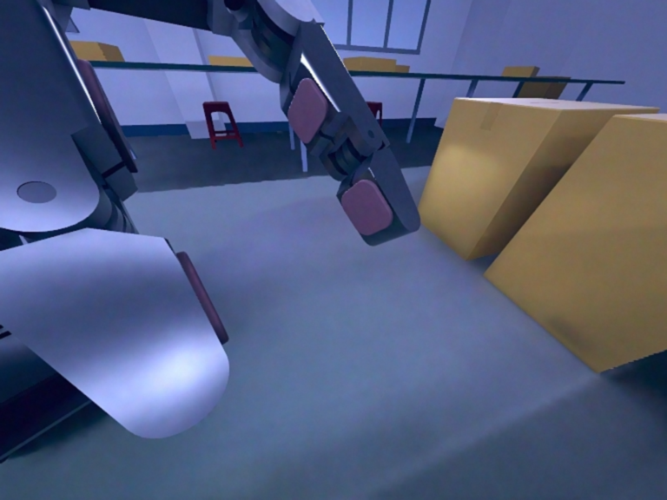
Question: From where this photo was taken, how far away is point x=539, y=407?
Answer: Depth: 0.562 m.

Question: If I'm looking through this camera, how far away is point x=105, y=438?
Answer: Around 0.495 m.

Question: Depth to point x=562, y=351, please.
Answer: About 0.680 m from the camera.

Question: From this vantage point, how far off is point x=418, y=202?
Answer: It's roughly 1.487 m from the lens.

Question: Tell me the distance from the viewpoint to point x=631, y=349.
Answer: 0.554 m or so.

